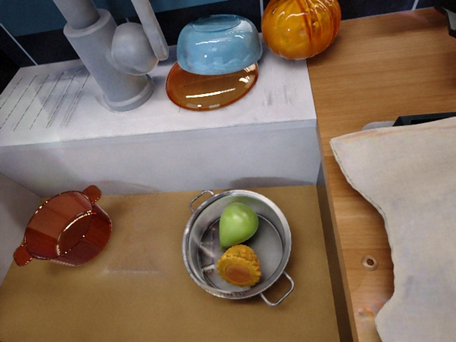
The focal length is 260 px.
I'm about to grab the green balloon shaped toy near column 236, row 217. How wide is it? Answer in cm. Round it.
~3cm
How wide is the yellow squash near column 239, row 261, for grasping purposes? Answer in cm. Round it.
~4cm
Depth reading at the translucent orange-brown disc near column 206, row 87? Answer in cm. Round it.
~22cm
